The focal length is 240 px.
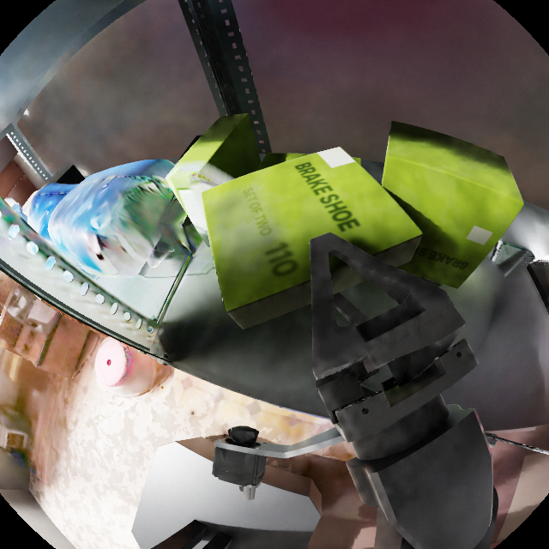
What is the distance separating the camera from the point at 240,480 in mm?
93

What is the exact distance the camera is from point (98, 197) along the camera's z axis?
0.732ft

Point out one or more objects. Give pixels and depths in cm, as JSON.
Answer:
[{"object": "blue plastic packet", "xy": [123, 202], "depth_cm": 22.9}]

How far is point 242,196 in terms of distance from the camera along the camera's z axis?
187 mm

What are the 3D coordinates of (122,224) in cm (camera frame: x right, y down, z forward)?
(-17.1, -5.6, 23.0)

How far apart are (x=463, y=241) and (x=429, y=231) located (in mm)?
36

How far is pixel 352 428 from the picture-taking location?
7.1 centimetres

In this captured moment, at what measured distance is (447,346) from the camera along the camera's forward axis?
0.284ft

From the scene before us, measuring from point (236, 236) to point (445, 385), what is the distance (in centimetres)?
15.0

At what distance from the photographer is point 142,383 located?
958 millimetres

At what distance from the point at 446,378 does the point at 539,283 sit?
1.045ft

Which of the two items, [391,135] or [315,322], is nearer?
[315,322]

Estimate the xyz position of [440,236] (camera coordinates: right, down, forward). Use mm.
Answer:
(149, -34, 181)

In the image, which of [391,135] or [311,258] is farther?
[391,135]

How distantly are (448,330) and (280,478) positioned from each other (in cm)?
87.3

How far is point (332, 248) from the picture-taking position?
0.420 ft

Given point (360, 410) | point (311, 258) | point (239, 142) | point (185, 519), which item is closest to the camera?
point (360, 410)

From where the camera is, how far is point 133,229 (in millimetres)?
242
